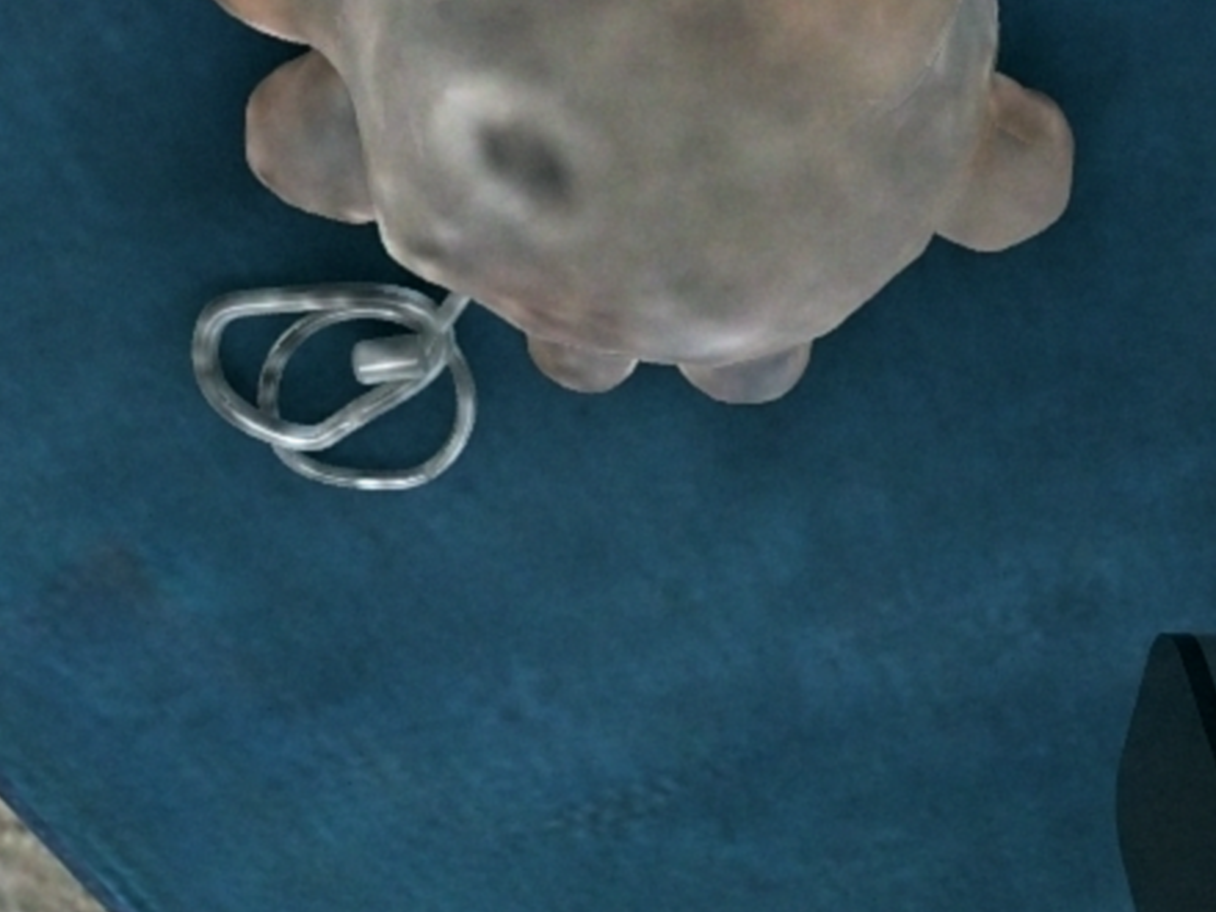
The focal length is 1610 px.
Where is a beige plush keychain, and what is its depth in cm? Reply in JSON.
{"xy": [653, 92], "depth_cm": 12.5}
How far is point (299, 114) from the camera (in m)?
0.16
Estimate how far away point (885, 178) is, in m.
0.14
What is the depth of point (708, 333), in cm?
14.4
